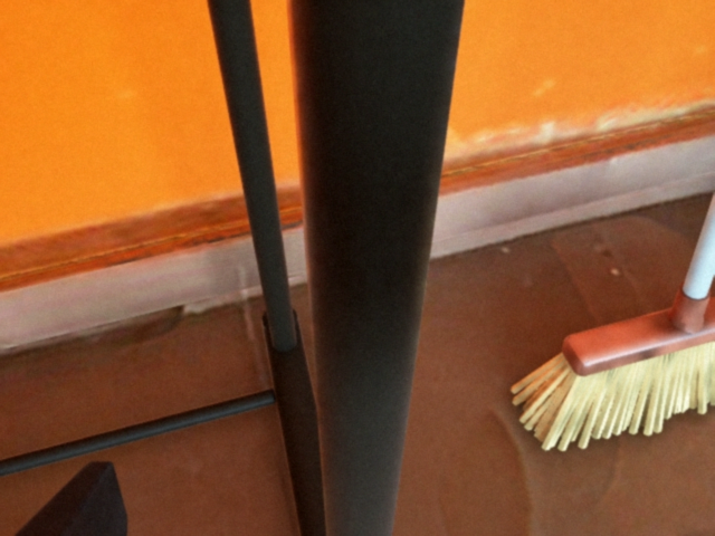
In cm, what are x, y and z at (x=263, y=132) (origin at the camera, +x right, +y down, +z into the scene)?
(-5.8, -8.4, 48.5)

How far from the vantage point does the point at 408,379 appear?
0.555 feet

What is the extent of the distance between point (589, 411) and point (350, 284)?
61.2cm

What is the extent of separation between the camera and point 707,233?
1.980 ft

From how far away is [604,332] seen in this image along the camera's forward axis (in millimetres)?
672

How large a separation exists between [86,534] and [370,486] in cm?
11.9

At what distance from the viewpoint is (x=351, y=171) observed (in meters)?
0.111

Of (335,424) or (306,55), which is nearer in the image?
(306,55)

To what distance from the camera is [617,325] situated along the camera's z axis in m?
0.677

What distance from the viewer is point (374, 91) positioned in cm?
9.8

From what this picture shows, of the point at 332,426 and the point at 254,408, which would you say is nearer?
the point at 332,426

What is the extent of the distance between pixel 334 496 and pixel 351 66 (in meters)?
0.153

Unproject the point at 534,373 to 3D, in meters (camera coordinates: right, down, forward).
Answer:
(0.162, 0.096, 0.717)

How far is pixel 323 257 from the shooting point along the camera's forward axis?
5.16 inches

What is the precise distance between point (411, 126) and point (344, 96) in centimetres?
1.1

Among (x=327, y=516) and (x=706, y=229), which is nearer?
(x=327, y=516)

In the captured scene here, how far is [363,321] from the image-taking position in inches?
5.57
